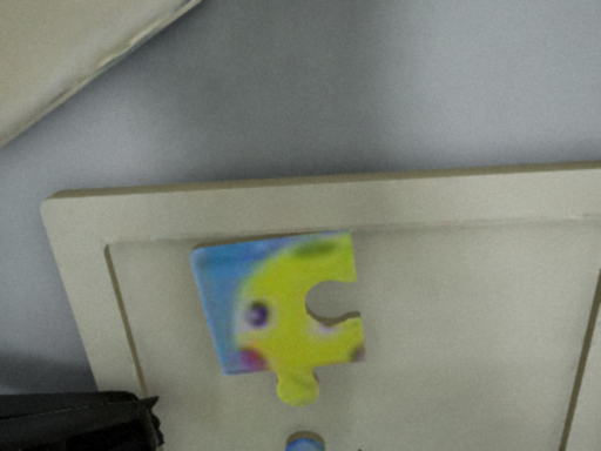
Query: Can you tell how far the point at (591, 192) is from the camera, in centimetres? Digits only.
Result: 7.7
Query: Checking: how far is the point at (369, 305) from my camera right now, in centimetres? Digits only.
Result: 9.0
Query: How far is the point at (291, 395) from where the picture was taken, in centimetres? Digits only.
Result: 9.7
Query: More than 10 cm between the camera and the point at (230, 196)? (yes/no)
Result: No
